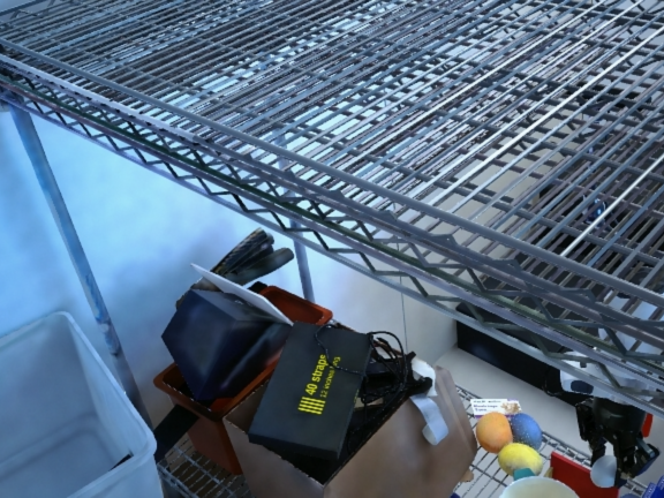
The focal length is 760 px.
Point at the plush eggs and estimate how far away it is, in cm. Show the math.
Location: (505, 432)
Edge pixels: (476, 438), (541, 438)
Span in the image = 541 - 476 = 65 px
Real span ~ 12.7 cm
Distance from the camera = focal length * real span / span in the image = 760 * 12.7 / 65 = 148.5 cm
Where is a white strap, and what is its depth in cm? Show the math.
Location: (431, 432)
Edge pixels: (415, 356), (436, 444)
Span in the image = sqrt((436 - 415)**2 + (444 - 356)**2) = 90 px
Real span ~ 17.0 cm
Distance from the camera = focal length * real span / span in the image = 760 * 17.0 / 90 = 143.6 cm
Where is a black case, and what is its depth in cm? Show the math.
Location: (311, 405)
Edge pixels: (269, 379), (354, 405)
Span in the image = sqrt((354 - 269)**2 + (405 - 379)**2) = 89 px
Real span ~ 16.0 cm
Distance from the camera = focal length * real span / span in the image = 760 * 16.0 / 89 = 136.6 cm
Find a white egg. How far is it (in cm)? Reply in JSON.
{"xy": [604, 480], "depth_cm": 112.9}
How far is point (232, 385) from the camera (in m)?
1.426
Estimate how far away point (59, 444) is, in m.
1.470
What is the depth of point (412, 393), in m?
1.350
